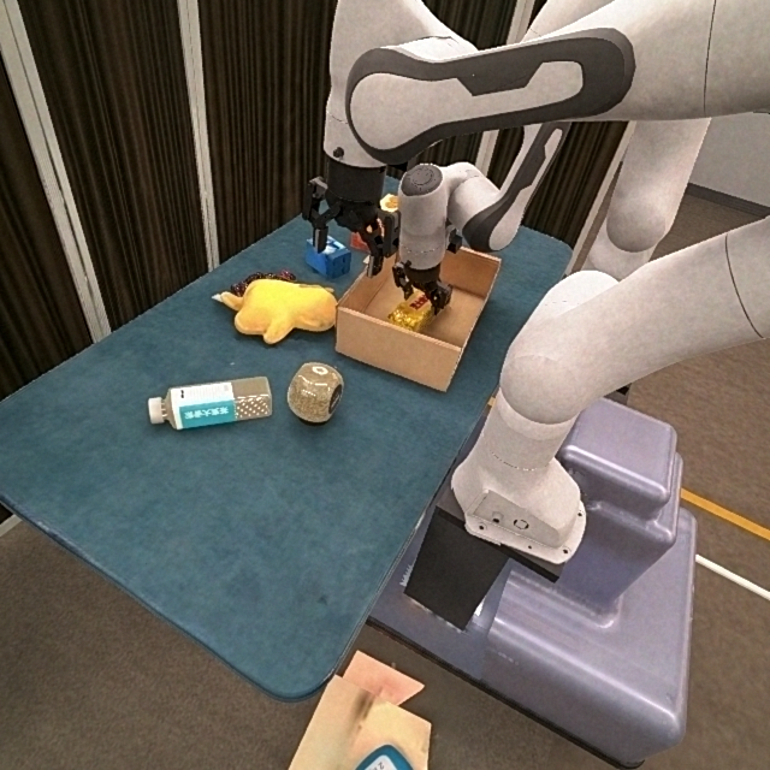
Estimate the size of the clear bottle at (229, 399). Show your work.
Actual size ≈ 18.1 cm
Opposite edges: (161, 410), (271, 394)
Size in the image = √((271 - 161)² + (410 - 394)²) = 111 px
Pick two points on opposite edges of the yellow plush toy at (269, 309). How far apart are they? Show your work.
Actual size ≈ 20.2 cm
Opposite edges: (234, 319), (331, 294)
Size in the image = √((331 - 234)² + (319 - 294)²) = 100 px
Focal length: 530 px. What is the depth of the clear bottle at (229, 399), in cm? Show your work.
Depth = focal length × actual size / size in the image = 530 × 18.1 / 111 = 86.4 cm
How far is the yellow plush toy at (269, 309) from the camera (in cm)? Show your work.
Depth = focal length × actual size / size in the image = 530 × 20.2 / 100 = 107.1 cm
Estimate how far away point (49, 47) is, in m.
1.018
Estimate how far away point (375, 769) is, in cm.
110.3
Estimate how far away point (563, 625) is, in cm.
112.7
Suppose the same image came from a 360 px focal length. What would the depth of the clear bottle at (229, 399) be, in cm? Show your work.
Depth = focal length × actual size / size in the image = 360 × 18.1 / 111 = 58.7 cm
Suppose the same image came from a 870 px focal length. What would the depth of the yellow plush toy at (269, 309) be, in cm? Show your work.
Depth = focal length × actual size / size in the image = 870 × 20.2 / 100 = 175.7 cm
